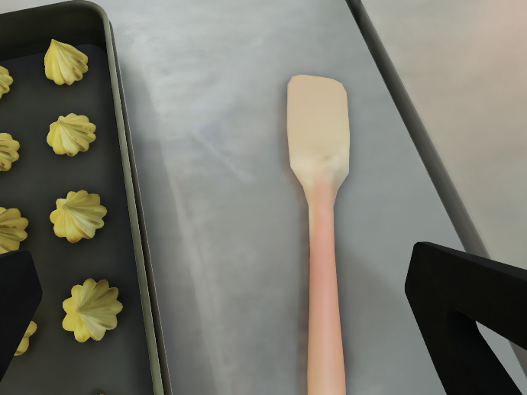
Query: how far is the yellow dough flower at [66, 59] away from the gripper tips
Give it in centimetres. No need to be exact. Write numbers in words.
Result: twenty-four centimetres
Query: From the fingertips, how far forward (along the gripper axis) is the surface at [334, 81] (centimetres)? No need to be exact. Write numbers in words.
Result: twenty-one centimetres
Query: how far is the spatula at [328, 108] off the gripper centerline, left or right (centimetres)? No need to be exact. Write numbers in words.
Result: right seven centimetres
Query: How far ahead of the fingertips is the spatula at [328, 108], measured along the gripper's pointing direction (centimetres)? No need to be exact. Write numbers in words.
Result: nineteen centimetres
